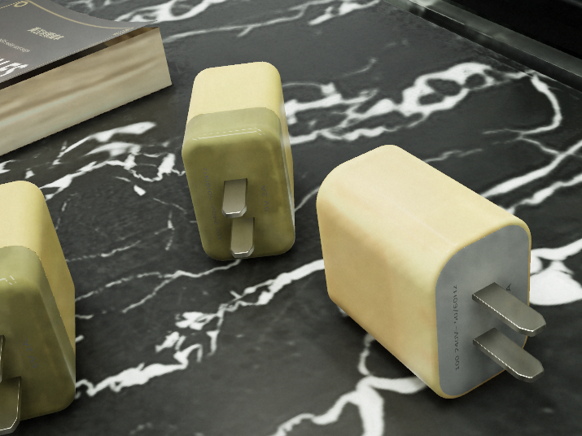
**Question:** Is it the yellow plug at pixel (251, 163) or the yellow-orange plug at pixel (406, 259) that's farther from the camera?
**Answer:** the yellow plug

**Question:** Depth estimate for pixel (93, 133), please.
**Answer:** about 32.8 centimetres

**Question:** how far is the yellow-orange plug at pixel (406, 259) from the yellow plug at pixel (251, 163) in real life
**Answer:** about 6.5 centimetres

